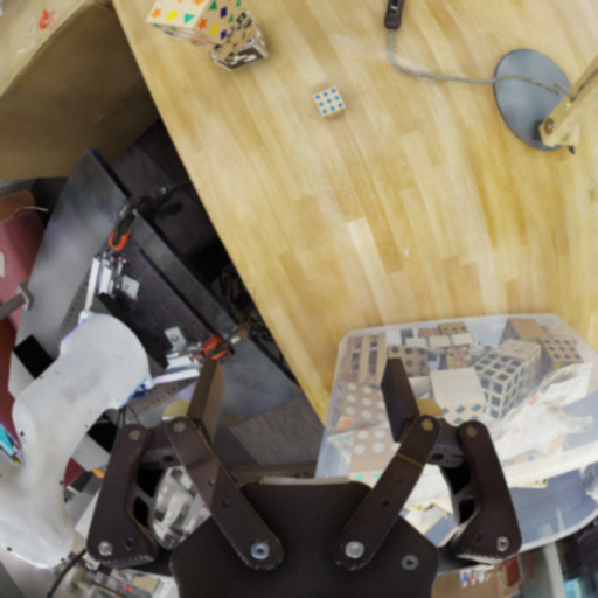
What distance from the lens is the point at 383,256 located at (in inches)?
15.64

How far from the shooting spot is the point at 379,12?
0.246m

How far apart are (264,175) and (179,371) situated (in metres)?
0.349

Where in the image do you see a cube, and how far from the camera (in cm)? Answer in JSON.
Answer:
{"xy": [244, 34], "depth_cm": 23.0}

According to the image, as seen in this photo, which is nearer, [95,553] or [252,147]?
[95,553]

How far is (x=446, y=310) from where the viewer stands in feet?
1.362

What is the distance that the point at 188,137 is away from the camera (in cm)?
36.2

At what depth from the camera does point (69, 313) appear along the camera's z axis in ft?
1.777

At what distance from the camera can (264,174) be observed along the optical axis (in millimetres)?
374

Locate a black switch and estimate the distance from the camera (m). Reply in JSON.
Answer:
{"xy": [389, 18], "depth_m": 0.237}

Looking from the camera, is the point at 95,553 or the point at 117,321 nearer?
the point at 95,553

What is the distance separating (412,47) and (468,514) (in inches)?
17.47

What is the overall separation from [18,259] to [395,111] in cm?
159.1

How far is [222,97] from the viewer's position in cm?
33.1

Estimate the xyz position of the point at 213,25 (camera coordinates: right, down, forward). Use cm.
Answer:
(-7.4, -23.8, 17.6)

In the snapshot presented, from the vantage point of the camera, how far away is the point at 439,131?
1.011 ft

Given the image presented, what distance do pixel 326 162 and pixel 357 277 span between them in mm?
163

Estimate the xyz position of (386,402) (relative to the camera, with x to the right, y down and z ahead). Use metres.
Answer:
(0.043, 0.051, 0.139)
